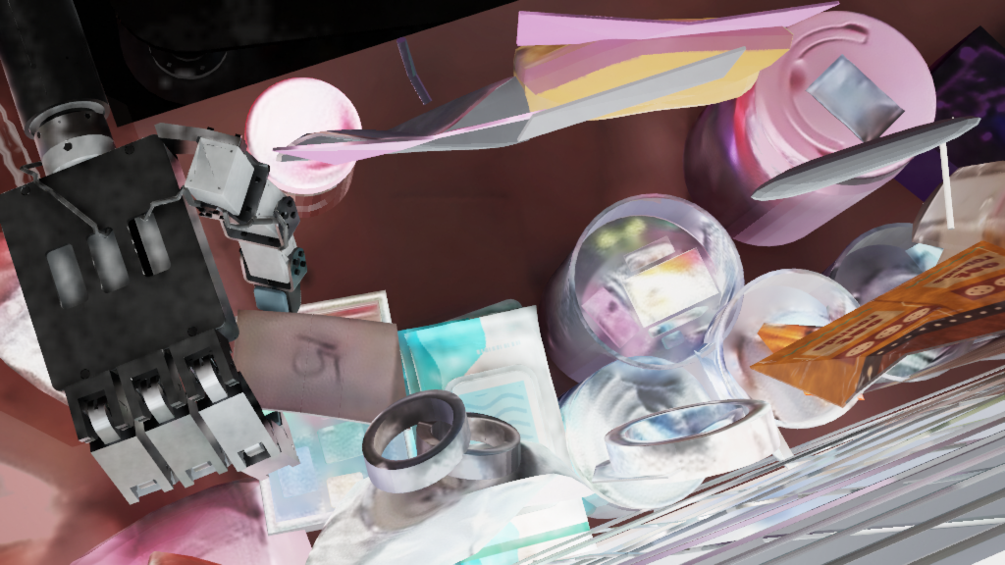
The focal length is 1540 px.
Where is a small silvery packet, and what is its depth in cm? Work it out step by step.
Pixel: (841, 80)
Opposite edges: (823, 72), (887, 129)
Apparent size = √((887 - 823)² + (129 - 72)²) = 86 px
True size ≈ 5.8 cm
Distance from the camera = focal length · true size / apparent size = 1540 · 5.8 / 86 = 103.9 cm
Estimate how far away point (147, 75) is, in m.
1.699
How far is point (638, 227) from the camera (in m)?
1.095
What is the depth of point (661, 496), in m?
1.034
